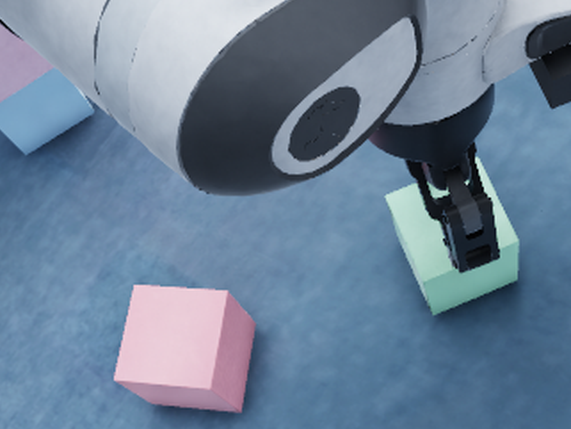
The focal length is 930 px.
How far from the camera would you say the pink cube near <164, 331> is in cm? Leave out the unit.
64.6
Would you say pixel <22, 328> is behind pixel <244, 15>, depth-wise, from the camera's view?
Yes.
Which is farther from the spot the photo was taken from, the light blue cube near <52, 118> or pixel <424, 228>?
light blue cube near <52, 118>
